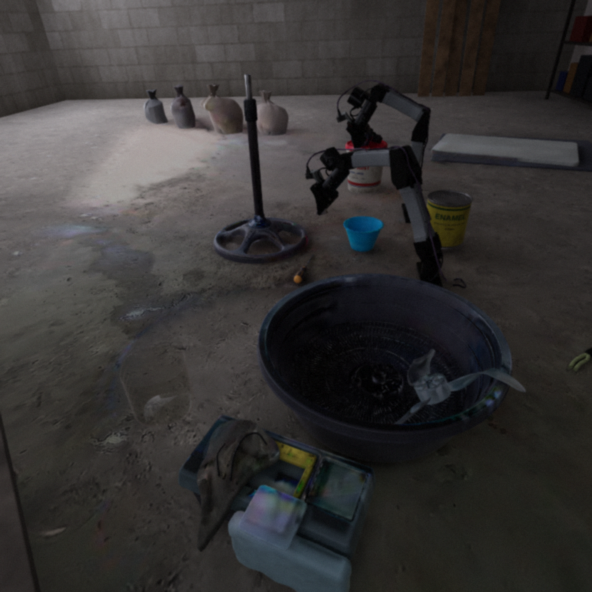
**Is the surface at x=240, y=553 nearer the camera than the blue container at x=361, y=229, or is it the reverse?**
The surface at x=240, y=553

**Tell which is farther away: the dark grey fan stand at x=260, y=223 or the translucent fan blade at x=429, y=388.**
The dark grey fan stand

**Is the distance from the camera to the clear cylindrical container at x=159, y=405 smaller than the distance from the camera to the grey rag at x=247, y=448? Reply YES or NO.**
NO

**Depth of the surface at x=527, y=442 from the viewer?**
Approx. 926 mm

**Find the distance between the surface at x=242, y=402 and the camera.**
Approx. 1053 mm

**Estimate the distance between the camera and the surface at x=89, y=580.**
Approx. 723 mm

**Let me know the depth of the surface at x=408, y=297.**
Approx. 1179 mm

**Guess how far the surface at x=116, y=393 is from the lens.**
Approx. 1095 mm

